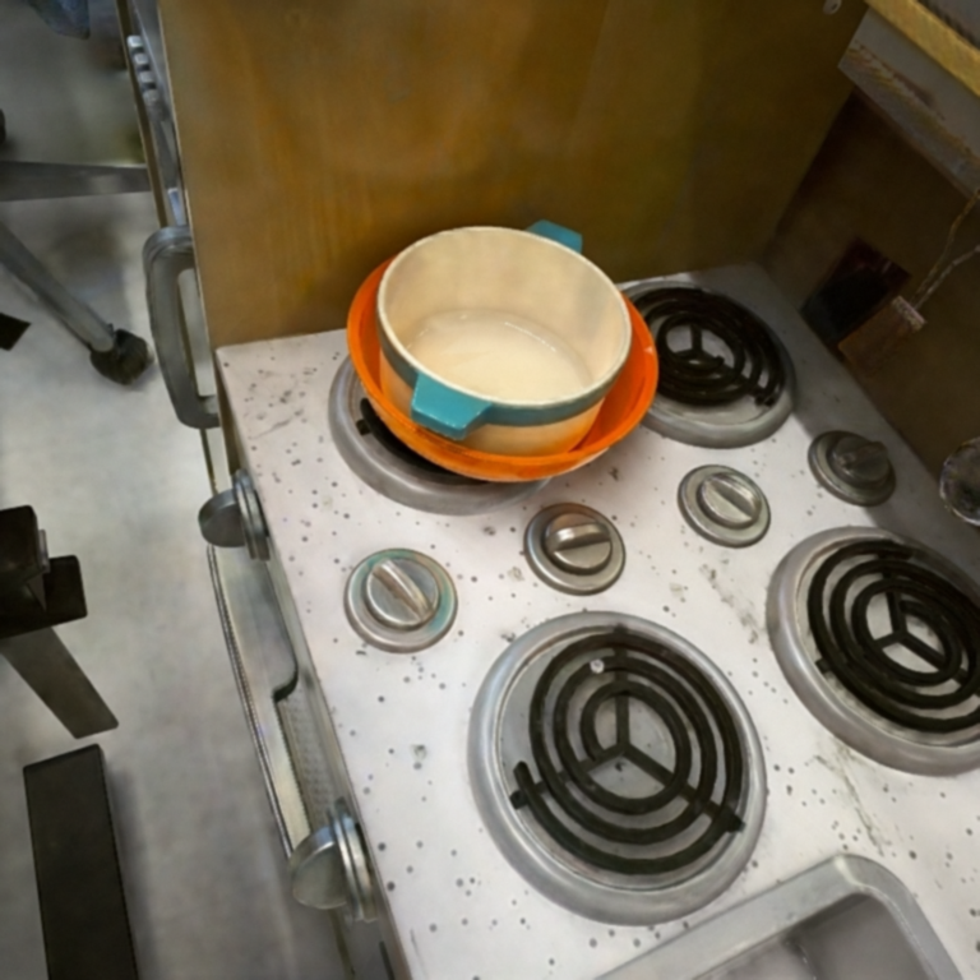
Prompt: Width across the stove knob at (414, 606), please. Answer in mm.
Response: 37

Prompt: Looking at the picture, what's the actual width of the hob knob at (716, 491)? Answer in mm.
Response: 36

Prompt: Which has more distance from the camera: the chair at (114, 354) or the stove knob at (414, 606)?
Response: chair

